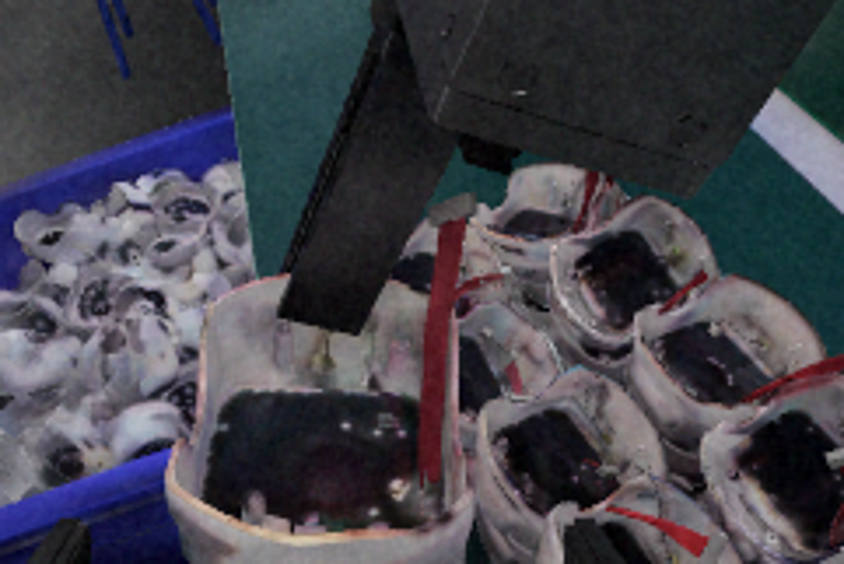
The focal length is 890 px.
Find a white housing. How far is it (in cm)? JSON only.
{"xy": [677, 264], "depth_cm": 51.1}
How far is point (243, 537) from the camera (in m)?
0.178
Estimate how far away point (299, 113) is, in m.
0.903
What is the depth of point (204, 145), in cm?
115.1
